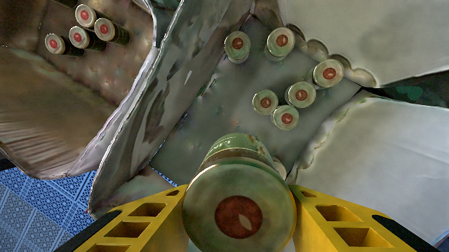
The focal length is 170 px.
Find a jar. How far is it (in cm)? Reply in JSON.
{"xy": [222, 190], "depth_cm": 7.0}
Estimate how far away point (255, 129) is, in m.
0.397
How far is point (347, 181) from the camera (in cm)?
27.0
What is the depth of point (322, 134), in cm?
35.3
